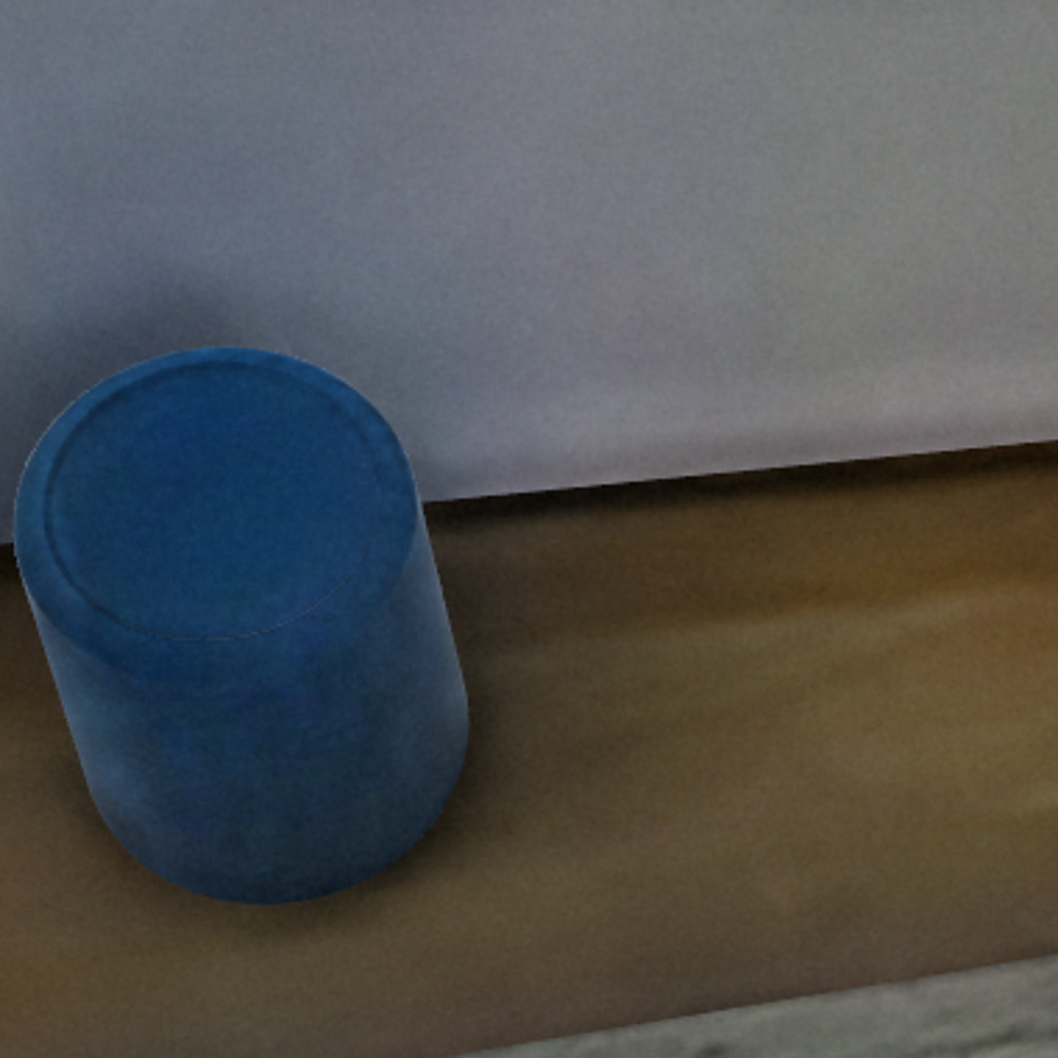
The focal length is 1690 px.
The physical width of the blue cylinder comes out to 62 millimetres.
